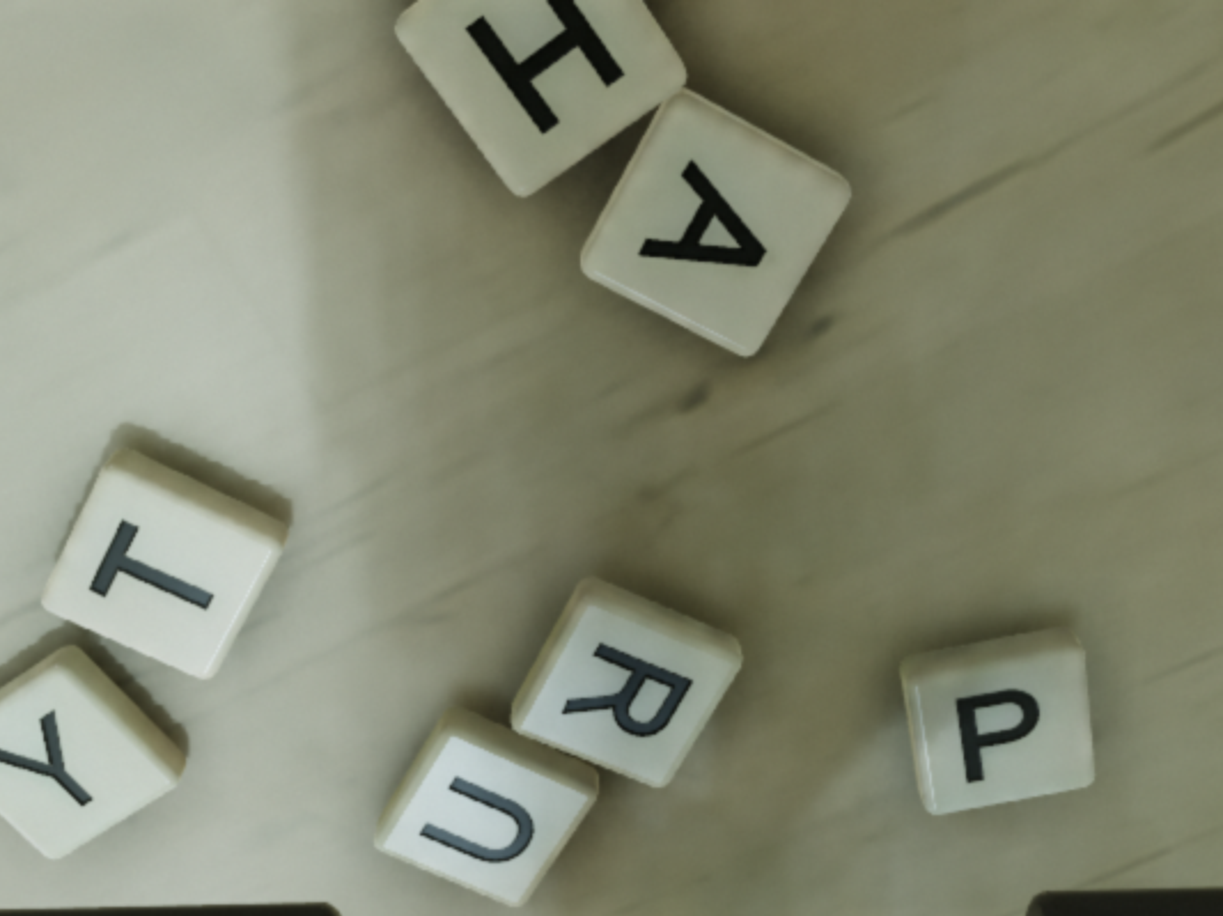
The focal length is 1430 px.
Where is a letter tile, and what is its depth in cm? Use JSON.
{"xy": [694, 196], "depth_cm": 12.9}
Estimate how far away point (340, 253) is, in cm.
13.5
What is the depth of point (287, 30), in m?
0.127
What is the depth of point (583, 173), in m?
0.133
